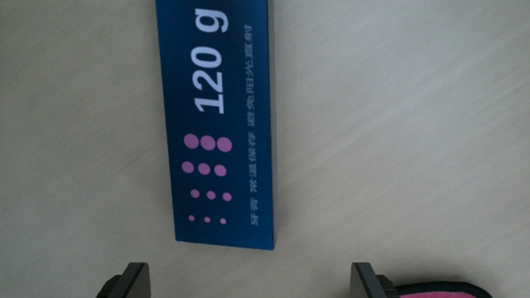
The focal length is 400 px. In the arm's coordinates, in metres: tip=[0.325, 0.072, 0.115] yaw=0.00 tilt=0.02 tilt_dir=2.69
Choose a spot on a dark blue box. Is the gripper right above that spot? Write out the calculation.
Dark blue box: at (239, 69)
Where the gripper would land: (255, 223)
Gap right in the image ≈ -0.008 m
Gap up in the image ≈ 0.086 m
Image right, in the arm's axes = (cos(yaw), sin(yaw)) = (cos(0.00), sin(0.00)) = (1.000, 0.000)
Image up, in the arm's axes = (-sin(yaw), cos(yaw)) = (0.000, 1.000)
Move = gap right × image right + gap up × image up = -0.008 × (1.000, 0.000) + 0.086 × (0.000, 1.000) = (-0.008, 0.086) m
Goal = tip + move = (0.325, 0.072) + (-0.008, 0.086) = (0.317, 0.158) m
Distance to move = √((-0.008)² + 0.086²) = 0.086 m
Lined up (within 0.02 m)? 0.086 ≥ 0.02, so no
